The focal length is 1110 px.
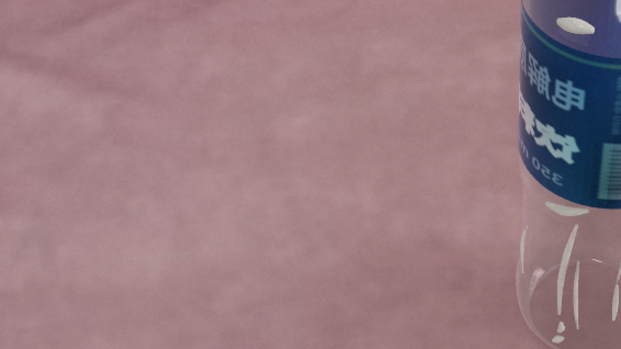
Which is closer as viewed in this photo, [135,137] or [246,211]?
[246,211]

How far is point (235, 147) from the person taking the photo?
0.536 m

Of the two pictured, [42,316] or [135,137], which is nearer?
[42,316]

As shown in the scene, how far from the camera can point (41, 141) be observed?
557 millimetres

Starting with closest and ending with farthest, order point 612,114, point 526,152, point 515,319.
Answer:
1. point 612,114
2. point 526,152
3. point 515,319

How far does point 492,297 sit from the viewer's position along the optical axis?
46.0 cm

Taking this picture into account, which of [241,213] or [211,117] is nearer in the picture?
[241,213]

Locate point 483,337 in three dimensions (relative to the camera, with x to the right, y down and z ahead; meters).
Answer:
(0.070, 0.066, 0.447)

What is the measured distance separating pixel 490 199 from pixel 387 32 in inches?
4.93

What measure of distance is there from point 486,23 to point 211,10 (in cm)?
15.0

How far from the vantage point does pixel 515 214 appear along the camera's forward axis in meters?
0.487

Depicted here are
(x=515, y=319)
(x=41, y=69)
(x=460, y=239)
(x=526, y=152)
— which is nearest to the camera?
(x=526, y=152)

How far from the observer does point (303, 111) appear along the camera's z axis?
54.7 cm

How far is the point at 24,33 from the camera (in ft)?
2.013

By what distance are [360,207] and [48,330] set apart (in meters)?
0.147

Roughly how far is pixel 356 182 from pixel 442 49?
96mm

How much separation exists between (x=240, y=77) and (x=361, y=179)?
0.097 metres

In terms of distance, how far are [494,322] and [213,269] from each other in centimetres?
12.5

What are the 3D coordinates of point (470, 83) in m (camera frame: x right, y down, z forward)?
(0.079, -0.045, 0.545)

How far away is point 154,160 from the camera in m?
0.535

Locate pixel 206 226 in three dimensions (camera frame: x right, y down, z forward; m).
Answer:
(-0.047, 0.024, 0.505)

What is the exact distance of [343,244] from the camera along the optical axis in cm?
49.0

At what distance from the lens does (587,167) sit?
0.347m
